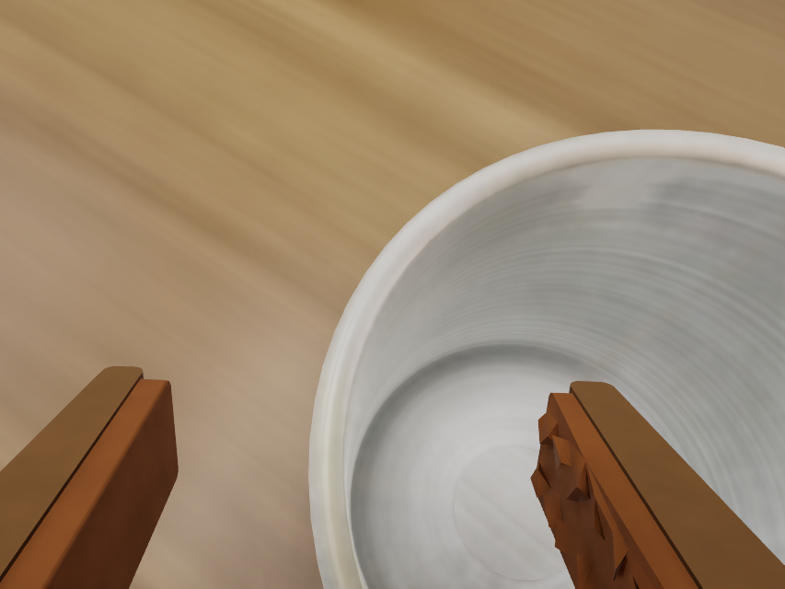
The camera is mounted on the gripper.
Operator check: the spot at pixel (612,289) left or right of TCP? That's right.
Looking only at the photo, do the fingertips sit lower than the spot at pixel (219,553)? No.
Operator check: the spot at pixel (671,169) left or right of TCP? That's right.
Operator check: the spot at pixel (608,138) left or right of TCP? That's right.
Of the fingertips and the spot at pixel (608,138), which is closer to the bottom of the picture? The fingertips are closer to the bottom edge than the spot at pixel (608,138).
